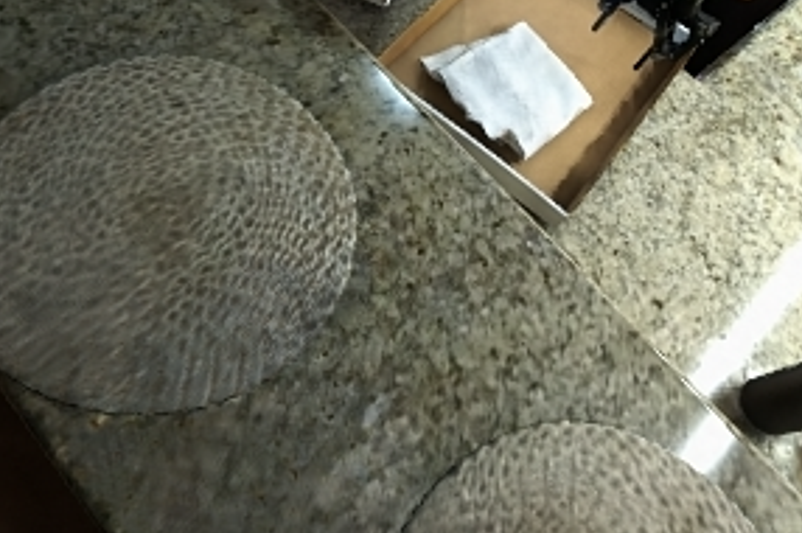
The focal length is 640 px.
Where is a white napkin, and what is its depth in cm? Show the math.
Position in the image: (500, 82)
Opposite edges: (473, 42), (555, 135)
Size in pixels = sqrt((555 - 473)^2 + (135 - 42)^2) = 124 px
Physical size: about 17.4 cm
Distance from the camera = focal length * physical size / size in pixels = 640 * 17.4 / 124 = 89.8 cm
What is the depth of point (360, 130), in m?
0.71
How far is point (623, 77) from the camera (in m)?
0.96
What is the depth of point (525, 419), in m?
0.61
